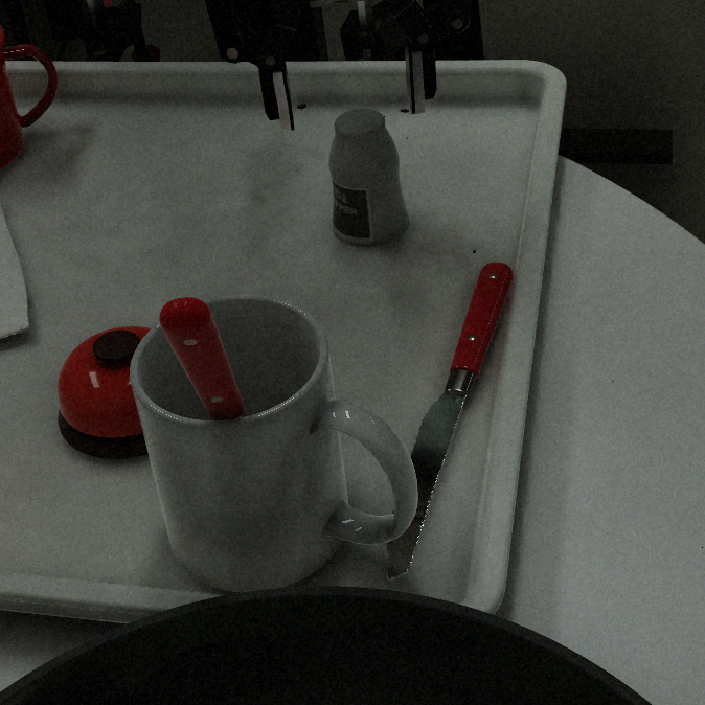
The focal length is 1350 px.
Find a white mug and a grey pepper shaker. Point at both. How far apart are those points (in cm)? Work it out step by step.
White mug: pixel (287, 481), depth ~ 53.5 cm
Grey pepper shaker: pixel (368, 209), depth ~ 74.6 cm
Difference across the image ~ 11.6 cm
Depth difference = 74.6 - 53.5 = 21.1 cm
Distance = sqrt(difference across the image**2 + depth difference**2) = sqrt(11.6**2 + 21.1**2) = 24.1 cm
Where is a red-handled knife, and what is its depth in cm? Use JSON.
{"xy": [485, 323], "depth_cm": 67.6}
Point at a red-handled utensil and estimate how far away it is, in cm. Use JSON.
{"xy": [189, 321], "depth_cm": 44.7}
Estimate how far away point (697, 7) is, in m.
2.492
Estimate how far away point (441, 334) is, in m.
0.689
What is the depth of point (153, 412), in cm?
52.2
